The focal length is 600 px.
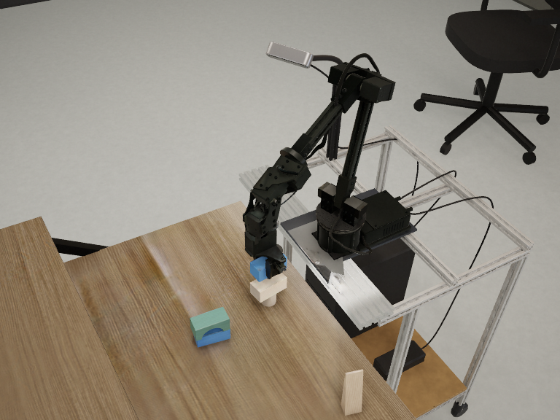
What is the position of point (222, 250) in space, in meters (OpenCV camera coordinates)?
(-0.118, 0.082, 1.219)

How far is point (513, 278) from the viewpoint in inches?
52.26

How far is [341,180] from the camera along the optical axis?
113.7 centimetres

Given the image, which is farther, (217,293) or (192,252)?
(192,252)

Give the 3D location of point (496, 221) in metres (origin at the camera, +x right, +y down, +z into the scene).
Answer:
(0.476, 0.025, 1.319)

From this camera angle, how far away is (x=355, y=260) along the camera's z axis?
1547mm

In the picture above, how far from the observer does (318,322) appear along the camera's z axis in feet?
3.570

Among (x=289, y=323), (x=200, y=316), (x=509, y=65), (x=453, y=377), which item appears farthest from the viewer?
(x=509, y=65)

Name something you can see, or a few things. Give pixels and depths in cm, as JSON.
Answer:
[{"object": "green block", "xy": [203, 327], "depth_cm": 100.2}, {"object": "blue rectangular block", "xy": [256, 270], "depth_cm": 103.5}]

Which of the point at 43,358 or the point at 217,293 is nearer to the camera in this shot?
the point at 43,358

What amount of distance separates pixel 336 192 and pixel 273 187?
250mm

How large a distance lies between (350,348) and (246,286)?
0.234 metres

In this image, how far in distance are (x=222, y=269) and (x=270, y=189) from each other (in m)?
0.303

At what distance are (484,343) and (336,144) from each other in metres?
0.622

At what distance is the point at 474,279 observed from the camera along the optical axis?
1226 millimetres

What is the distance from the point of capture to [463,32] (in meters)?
2.553

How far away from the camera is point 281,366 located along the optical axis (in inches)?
40.05

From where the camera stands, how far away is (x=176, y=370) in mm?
1007
